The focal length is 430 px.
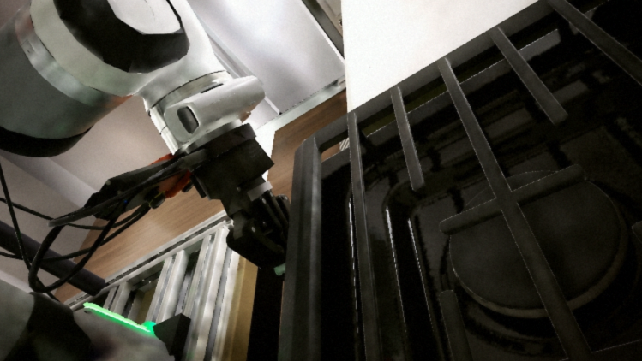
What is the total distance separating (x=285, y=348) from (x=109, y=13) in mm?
262

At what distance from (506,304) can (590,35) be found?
203 millimetres

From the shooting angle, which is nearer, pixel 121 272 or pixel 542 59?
pixel 542 59

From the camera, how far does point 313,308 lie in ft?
0.997

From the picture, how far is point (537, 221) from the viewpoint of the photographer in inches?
10.92

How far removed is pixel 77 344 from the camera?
1.196 feet

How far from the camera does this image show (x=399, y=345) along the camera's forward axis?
291 millimetres

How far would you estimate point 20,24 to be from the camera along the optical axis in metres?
0.301

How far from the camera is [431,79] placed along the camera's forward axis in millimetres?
401

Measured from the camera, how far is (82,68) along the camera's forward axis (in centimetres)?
30.2

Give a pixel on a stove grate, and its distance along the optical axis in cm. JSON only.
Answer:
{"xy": [301, 304], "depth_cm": 30.9}

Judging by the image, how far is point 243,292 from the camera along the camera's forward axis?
1.711 ft

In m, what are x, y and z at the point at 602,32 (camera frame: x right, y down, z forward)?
(0.198, -0.105, 0.303)

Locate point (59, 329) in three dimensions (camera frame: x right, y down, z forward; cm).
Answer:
(-21.9, 12.6, 35.9)

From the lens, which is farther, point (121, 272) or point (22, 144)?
point (121, 272)

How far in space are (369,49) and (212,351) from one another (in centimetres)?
43.3

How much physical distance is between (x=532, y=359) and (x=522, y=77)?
19.8 cm

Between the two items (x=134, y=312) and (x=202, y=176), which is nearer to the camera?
(x=202, y=176)
